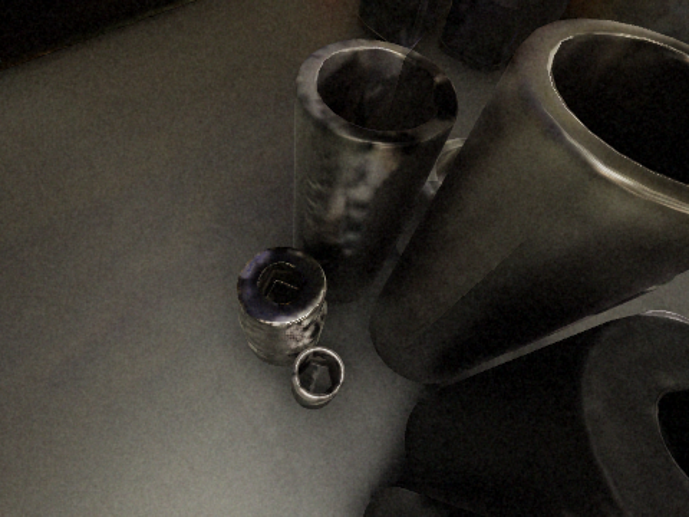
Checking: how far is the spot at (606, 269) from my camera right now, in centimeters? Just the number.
3.8

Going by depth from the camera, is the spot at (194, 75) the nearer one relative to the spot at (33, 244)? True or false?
false

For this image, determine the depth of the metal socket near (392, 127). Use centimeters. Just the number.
7.4

